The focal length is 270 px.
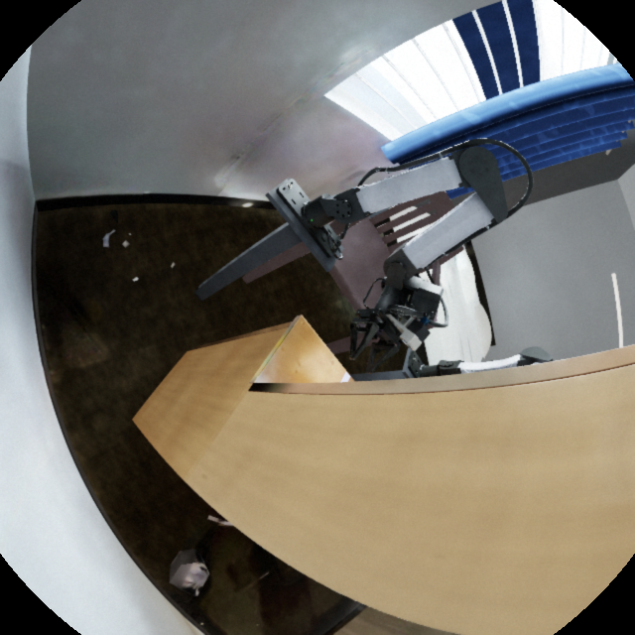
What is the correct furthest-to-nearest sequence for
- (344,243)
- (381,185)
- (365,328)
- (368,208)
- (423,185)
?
(344,243) > (365,328) > (368,208) > (381,185) > (423,185)

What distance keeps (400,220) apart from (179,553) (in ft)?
5.797

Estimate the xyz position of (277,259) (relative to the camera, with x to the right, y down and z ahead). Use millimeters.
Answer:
(-159, -229, 1052)

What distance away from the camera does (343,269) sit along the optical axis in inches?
40.33

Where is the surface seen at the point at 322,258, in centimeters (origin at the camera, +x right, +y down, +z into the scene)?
(1.2, -13.3, 60.3)

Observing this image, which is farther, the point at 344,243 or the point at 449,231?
the point at 344,243

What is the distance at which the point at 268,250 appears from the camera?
0.676 meters

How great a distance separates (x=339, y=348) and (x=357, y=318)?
0.719 m

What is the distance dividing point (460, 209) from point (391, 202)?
127mm

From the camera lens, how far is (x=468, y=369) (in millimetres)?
700

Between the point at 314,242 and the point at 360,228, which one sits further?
the point at 360,228

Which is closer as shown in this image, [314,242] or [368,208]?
[368,208]

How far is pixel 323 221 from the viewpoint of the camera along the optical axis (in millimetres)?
558

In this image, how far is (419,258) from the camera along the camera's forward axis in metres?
0.473

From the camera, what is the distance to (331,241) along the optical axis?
2.044ft

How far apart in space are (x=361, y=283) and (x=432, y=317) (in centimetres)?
58.6

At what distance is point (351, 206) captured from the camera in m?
0.487

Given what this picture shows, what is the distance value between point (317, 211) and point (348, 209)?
0.080m

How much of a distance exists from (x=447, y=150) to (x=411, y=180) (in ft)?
0.286

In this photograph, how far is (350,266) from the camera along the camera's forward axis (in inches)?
41.82

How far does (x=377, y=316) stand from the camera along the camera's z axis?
19.93 inches

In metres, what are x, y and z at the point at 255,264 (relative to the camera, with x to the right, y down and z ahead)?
(-0.172, -0.148, 0.736)

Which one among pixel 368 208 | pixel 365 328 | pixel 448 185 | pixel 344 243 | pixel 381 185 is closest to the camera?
pixel 448 185
